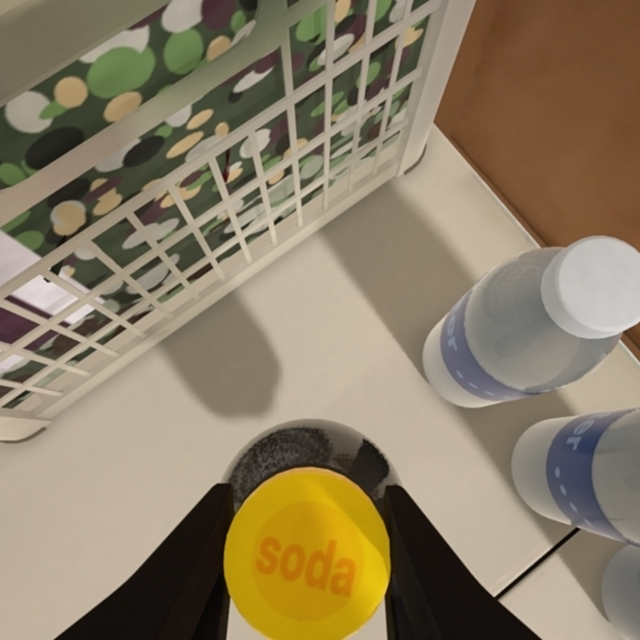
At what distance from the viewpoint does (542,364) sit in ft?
0.658

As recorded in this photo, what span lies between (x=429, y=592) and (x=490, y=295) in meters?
0.155

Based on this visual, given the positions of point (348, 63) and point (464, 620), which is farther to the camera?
point (348, 63)

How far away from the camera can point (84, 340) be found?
0.887 ft

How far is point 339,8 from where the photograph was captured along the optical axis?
197 mm

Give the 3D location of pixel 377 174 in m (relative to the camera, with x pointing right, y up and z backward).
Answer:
(0.033, 0.083, -0.338)

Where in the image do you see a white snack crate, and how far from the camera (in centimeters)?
(89,373), 31.1 centimeters

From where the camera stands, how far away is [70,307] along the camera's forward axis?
0.770 feet

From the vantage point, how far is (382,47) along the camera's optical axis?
0.237 meters

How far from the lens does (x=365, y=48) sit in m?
0.212

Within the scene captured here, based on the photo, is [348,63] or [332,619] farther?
[348,63]

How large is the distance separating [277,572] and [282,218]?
0.266m

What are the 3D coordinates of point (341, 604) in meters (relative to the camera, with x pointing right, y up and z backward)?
(0.003, -0.045, -0.094)

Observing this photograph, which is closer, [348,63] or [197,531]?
[197,531]

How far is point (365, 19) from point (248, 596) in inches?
7.64

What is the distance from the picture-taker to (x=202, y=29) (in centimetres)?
16.4

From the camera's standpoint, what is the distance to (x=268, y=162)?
25.8 cm

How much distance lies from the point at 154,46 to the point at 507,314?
136 millimetres
